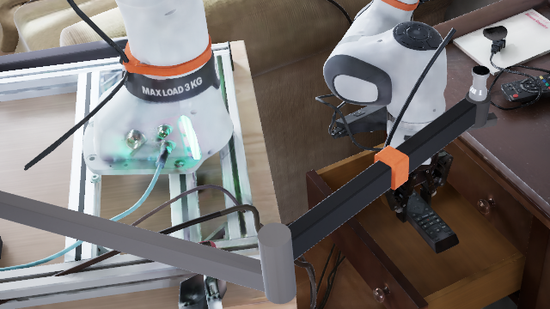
**Question:** Can you tell how far the black remote seen at (510, 90) is from the camera? Measure in m. Answer in JSON.
**Answer:** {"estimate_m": 1.49}

**Question:** Can you tell how far the point at (145, 256) is from the camera? Measure in m. Answer in JSON.
**Answer:** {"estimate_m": 0.75}

**Question:** Can you tell how far the dark grey remote seen at (429, 232) is from the camera? Measure in m. Answer in JSON.
**Answer:** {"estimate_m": 1.41}

**Question:** Can you tell how far the point at (101, 280) is from the camera? Measure in m. Answer in JSON.
**Answer:** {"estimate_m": 1.15}

